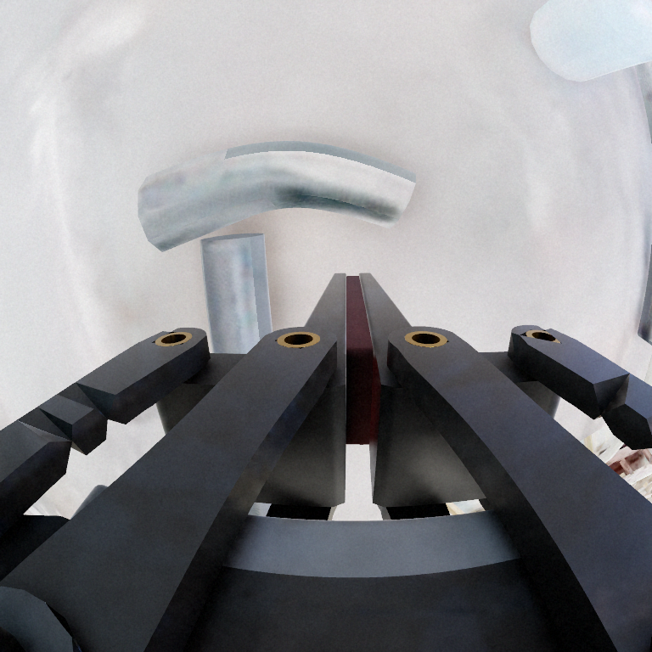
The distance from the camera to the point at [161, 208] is 12.6cm.
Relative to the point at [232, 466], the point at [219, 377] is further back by 2.3cm.
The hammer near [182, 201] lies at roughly 12.7cm from the camera.
